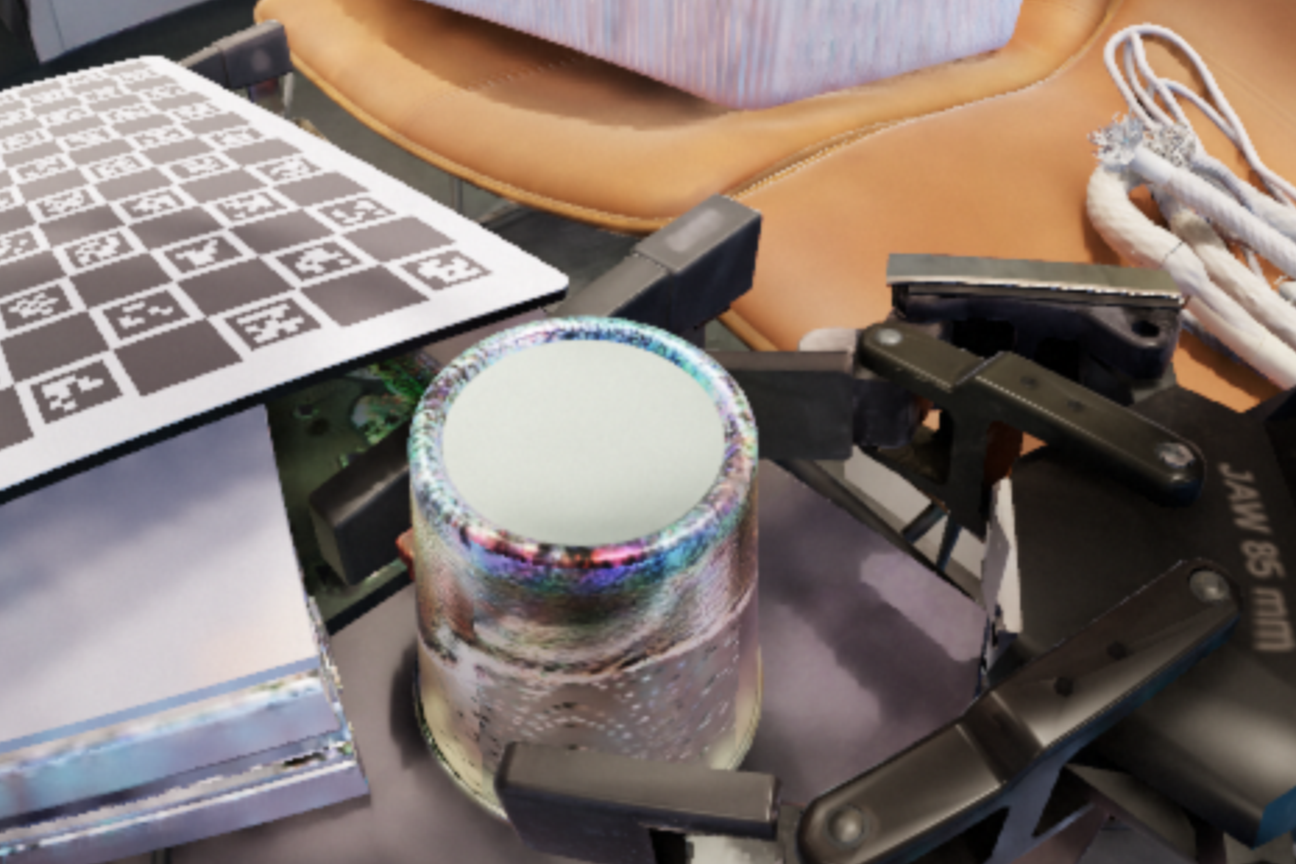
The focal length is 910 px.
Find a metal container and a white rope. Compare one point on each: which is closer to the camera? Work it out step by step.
Metal container: at (536, 461), depth ~ 13.3 cm
White rope: at (1294, 193), depth ~ 35.8 cm
Compare the depths: 13.3 < 35.8
Closer: metal container
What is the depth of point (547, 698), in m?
0.13
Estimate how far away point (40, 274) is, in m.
0.18
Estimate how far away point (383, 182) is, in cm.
22.8
